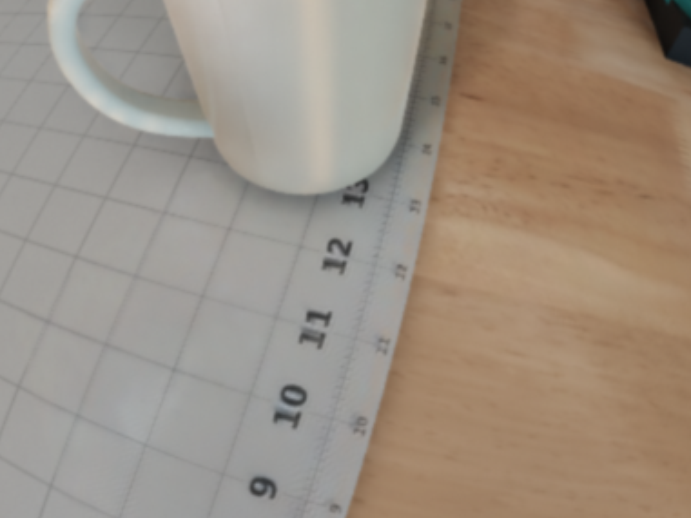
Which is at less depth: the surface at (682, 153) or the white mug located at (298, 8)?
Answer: Going with the white mug located at (298, 8).
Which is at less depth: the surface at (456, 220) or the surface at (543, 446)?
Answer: Going with the surface at (543, 446).
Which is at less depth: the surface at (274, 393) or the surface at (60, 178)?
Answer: Going with the surface at (274, 393).
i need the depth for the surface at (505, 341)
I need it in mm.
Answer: It's about 157 millimeters away.
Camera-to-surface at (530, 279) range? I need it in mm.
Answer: 166 millimeters.
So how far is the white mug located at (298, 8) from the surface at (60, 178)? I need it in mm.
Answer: Just about 131 millimeters.
